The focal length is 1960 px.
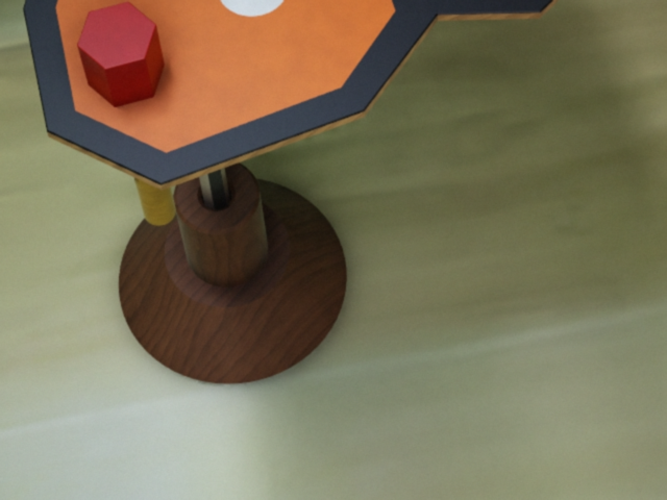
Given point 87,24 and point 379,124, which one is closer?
point 87,24

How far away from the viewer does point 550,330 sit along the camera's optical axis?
2.068 feet

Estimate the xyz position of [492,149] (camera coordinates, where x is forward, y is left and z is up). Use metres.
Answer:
(0.660, -0.054, 0.034)

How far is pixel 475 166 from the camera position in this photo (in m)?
0.658

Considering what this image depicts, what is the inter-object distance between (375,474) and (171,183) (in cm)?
22.0

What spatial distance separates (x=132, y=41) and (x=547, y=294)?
0.259 metres

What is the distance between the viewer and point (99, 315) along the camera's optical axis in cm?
63.8

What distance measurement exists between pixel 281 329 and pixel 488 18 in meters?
0.211

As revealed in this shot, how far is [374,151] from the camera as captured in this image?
2.170 feet

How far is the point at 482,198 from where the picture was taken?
65.2 centimetres

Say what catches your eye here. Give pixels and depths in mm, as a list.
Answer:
- pin (106, 45): 409 mm

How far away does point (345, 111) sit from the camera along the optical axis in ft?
1.372

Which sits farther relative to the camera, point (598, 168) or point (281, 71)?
point (598, 168)

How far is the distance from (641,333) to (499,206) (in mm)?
64

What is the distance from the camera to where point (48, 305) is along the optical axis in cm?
64.1

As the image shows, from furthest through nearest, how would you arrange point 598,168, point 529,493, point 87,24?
point 598,168
point 529,493
point 87,24

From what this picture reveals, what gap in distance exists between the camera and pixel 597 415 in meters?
0.617

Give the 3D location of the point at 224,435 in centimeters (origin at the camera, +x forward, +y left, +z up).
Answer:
(61.8, 3.4, -5.9)
